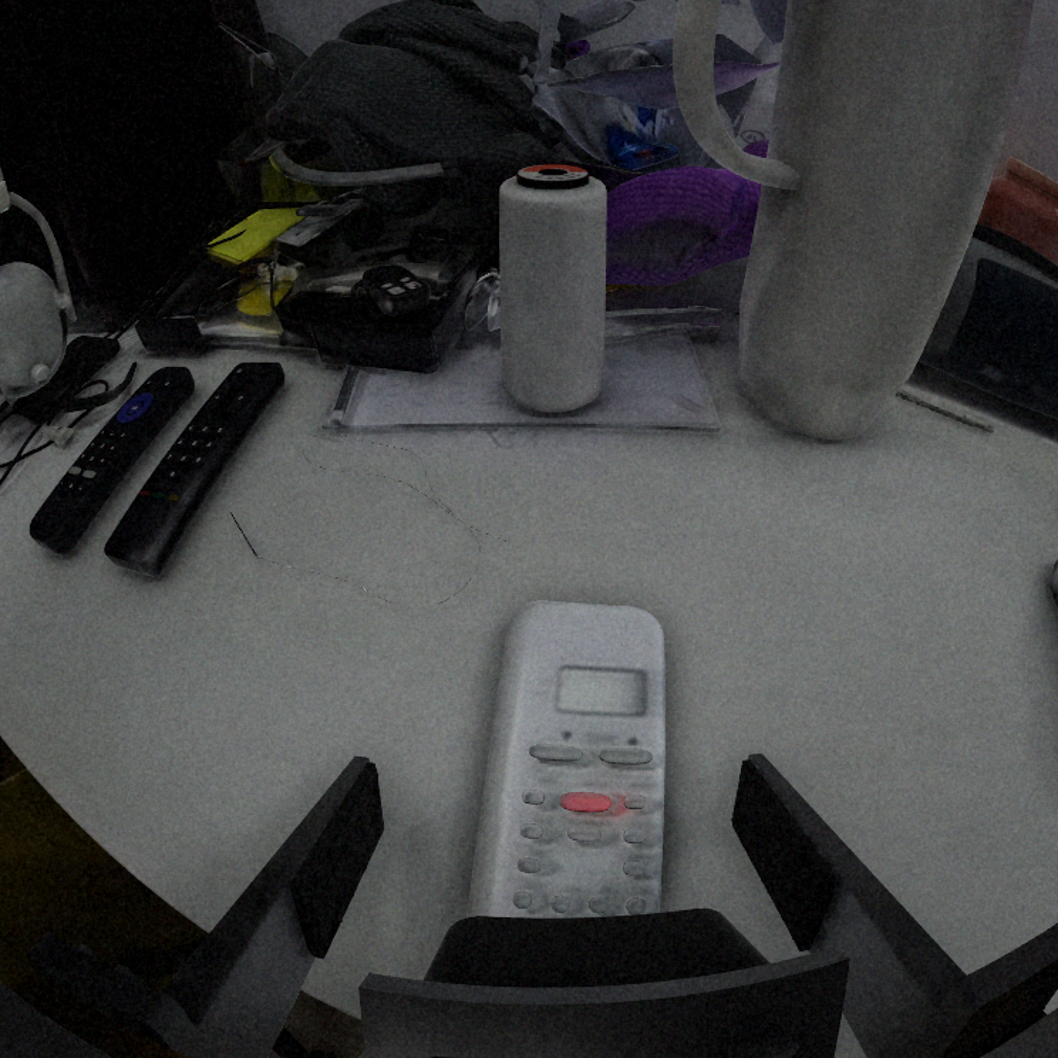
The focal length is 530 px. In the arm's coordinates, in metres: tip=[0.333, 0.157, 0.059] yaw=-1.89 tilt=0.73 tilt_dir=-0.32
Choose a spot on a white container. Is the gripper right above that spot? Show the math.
White container: at (879, 269)
Going straight down, the gripper lands at: (559, 810)
Error right in the image ≈ 0.127 m
Error up in the image ≈ 0.157 m
Image right, in the arm's axes = (cos(yaw), sin(yaw)) = (cos(-1.89), sin(-1.89)) = (-0.314, -0.949)
Image up, in the arm's axes = (-sin(yaw), cos(yaw)) = (0.949, -0.314)
Move = error right × image right + error up × image up = 0.127 × (-0.314, -0.949) + 0.157 × (0.949, -0.314) = (0.109, -0.170) m
Goal = tip + move = (0.333, 0.157) + (0.109, -0.170) = (0.442, -0.013) m
Length of the move = √(0.109² + (-0.170)²) = 0.202 m
Lined up (within 0.02 m)? 0.202 ≥ 0.02, so no
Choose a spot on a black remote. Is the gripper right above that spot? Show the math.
Black remote: at (83, 488)
Going straight down, the gripper lands at: (559, 810)
Error right in the image ≈ -0.247 m
Error up in the image ≈ 0.122 m
Image right, in the arm's axes = (cos(yaw), sin(yaw)) = (cos(-1.89), sin(-1.89)) = (-0.314, -0.949)
Image up, in the arm's axes = (-sin(yaw), cos(yaw)) = (0.949, -0.314)
Move = error right × image right + error up × image up = -0.247 × (-0.314, -0.949) + 0.122 × (0.949, -0.314) = (0.193, 0.196) m
Goal = tip + move = (0.333, 0.157) + (0.193, 0.196) = (0.526, 0.353) m
Length of the move = √(0.193² + 0.196²) = 0.275 m
Lined up (within 0.02 m)? 0.275 ≥ 0.02, so no
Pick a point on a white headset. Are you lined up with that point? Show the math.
White headset: at (0, 319)
Going straight down, the gripper lands at: (559, 810)
Error right in the image ≈ -0.363 m
Error up in the image ≈ 0.209 m
Image right, in the arm's axes = (cos(yaw), sin(yaw)) = (cos(-1.89), sin(-1.89)) = (-0.314, -0.949)
Image up, in the arm's axes = (-sin(yaw), cos(yaw)) = (0.949, -0.314)
Move = error right × image right + error up × image up = -0.363 × (-0.314, -0.949) + 0.209 × (0.949, -0.314) = (0.312, 0.279) m
Goal = tip + move = (0.333, 0.157) + (0.312, 0.279) = (0.645, 0.436) m
Length of the move = √(0.312² + 0.279²) = 0.419 m
Lined up (within 0.02 m)? 0.419 ≥ 0.02, so no
